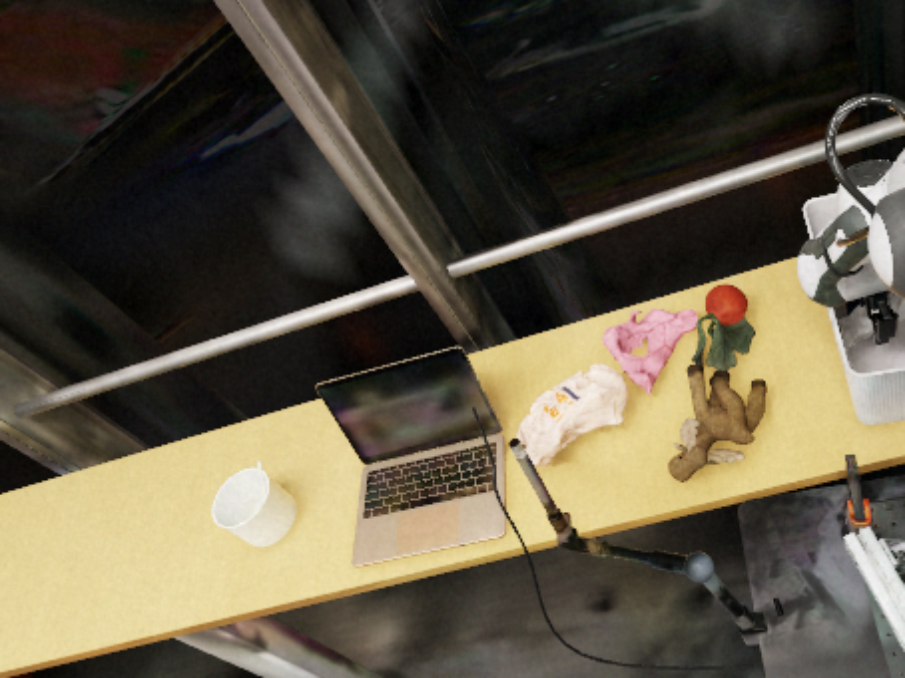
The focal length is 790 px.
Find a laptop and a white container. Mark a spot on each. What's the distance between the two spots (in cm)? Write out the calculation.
Laptop: at (379, 413), depth ≈ 151.3 cm
White container: at (256, 517), depth ≈ 149.1 cm
Difference across the image ≈ 29.8 cm
Depth difference = 151.3 - 149.1 = 2.2 cm
Total distance = √(difference across the image² + depth difference²) = √(29.8² + 2.2²) = 29.9 cm
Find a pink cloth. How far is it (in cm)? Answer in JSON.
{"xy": [666, 330], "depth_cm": 151.1}
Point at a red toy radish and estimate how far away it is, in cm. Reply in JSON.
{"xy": [734, 328], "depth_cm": 146.4}
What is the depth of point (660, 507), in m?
1.32
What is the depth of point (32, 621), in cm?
165.1
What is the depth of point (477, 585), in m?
2.19
